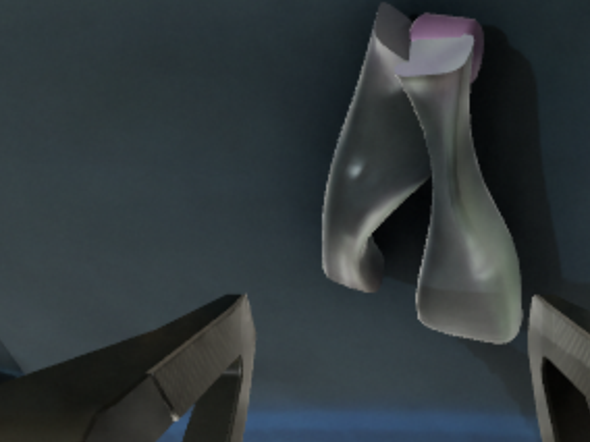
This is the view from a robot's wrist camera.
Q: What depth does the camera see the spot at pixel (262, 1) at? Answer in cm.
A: 16.5 centimetres
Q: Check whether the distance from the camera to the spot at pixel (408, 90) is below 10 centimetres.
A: no
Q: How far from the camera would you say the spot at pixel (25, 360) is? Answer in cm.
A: 28.4 centimetres
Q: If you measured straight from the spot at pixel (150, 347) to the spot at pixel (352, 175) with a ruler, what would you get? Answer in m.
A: 0.067 metres
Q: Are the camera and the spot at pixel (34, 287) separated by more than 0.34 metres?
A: no
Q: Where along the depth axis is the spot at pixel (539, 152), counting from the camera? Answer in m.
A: 0.177 metres
